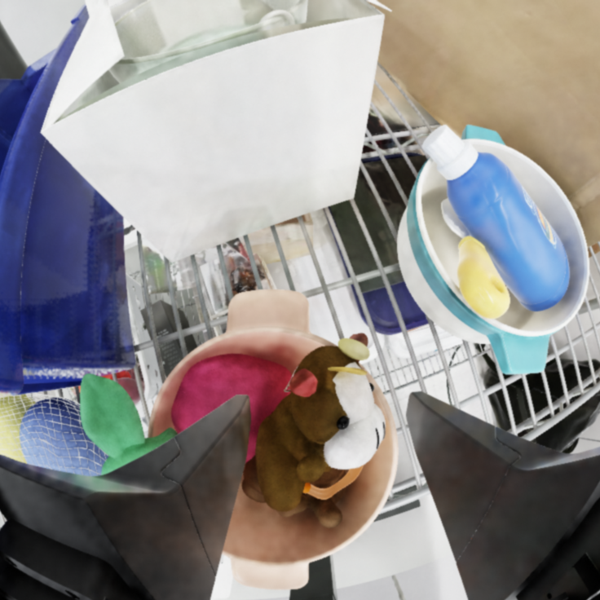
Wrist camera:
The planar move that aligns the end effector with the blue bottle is 8.2 centimeters to the right and 8.6 centimeters up.
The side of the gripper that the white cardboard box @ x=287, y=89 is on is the left.
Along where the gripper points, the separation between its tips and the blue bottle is 5.5 centimeters.
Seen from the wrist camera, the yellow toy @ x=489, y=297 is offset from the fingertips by 6.9 centimeters to the right.
